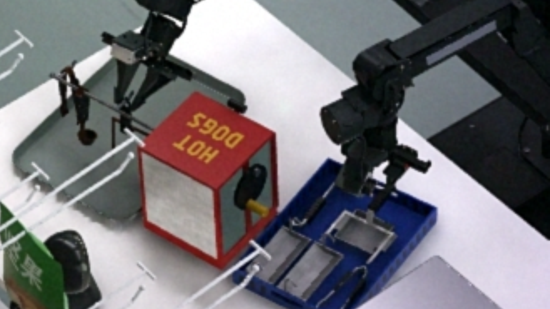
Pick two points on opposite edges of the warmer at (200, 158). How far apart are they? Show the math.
Real size: about 22.3 cm
Edge pixels: (140, 186), (267, 128)
Size in the image = sqrt((267 - 140)^2 + (186 - 128)^2) = 140 px
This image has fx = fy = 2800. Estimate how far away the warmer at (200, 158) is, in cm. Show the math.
Distance from the camera = focal length * real size / size in the image = 2800 * 22.3 / 140 = 446.0 cm
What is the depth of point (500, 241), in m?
4.43
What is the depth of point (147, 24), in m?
4.48
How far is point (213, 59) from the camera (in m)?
4.78
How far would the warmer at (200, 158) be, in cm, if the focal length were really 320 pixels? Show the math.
Distance from the camera = focal length * real size / size in the image = 320 * 22.3 / 140 = 51.0 cm
